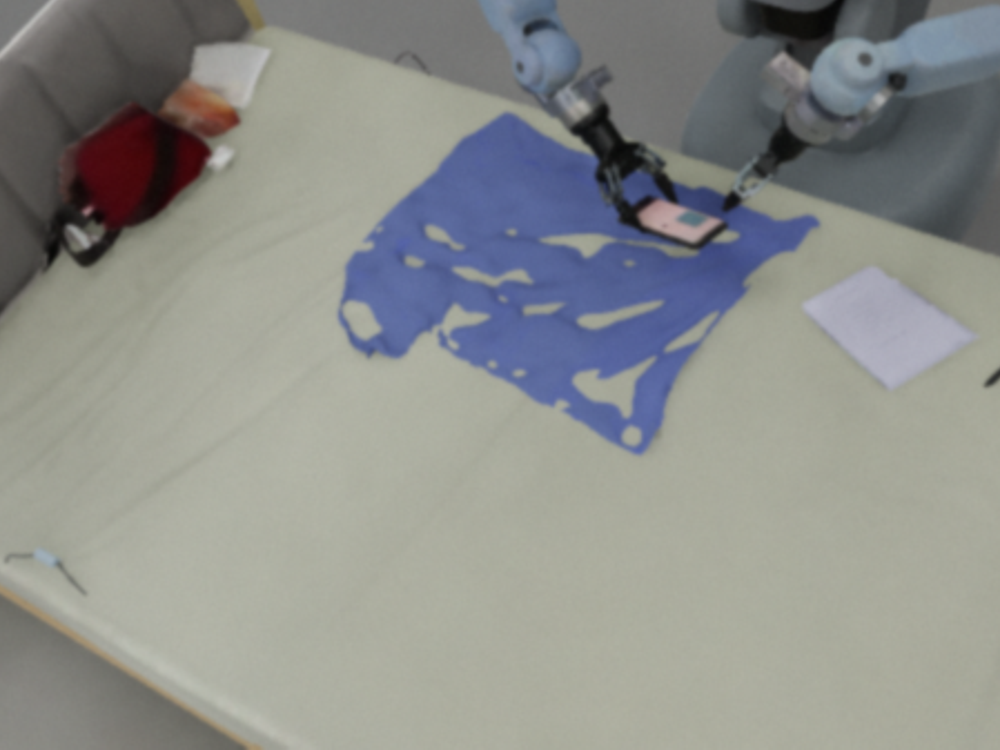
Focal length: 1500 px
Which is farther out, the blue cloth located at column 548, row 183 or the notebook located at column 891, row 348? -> blue cloth
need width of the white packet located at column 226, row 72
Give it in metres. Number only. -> 0.12
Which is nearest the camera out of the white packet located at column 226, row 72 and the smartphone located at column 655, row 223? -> smartphone
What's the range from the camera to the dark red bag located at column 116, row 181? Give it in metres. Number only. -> 2.66
